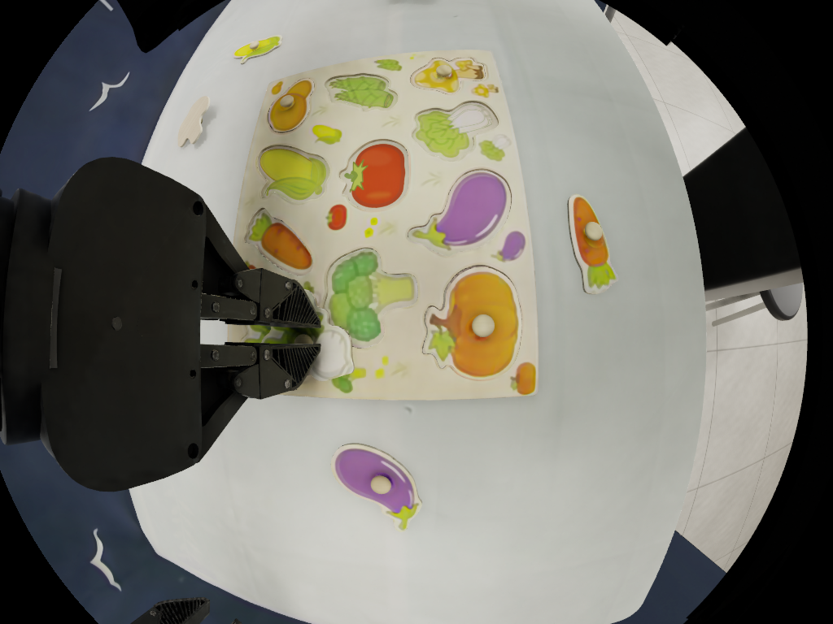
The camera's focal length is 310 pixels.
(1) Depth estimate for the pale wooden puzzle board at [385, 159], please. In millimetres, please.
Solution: About 205mm
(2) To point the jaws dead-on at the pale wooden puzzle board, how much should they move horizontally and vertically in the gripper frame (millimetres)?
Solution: Right 51mm and up 134mm
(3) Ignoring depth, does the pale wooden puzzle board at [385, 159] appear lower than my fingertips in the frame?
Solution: No
